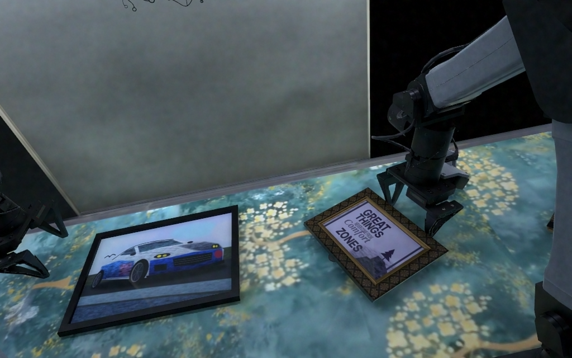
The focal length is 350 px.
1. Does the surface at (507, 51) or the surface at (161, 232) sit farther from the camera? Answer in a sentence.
The surface at (161, 232) is deeper.
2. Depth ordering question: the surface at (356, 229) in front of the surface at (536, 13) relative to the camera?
no
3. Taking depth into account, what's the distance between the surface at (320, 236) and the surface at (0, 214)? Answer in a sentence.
They're about 53.5 cm apart.
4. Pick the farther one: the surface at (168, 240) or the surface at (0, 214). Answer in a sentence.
The surface at (168, 240) is the more distant one.
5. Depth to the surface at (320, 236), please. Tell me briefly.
65.7 cm, roughly.
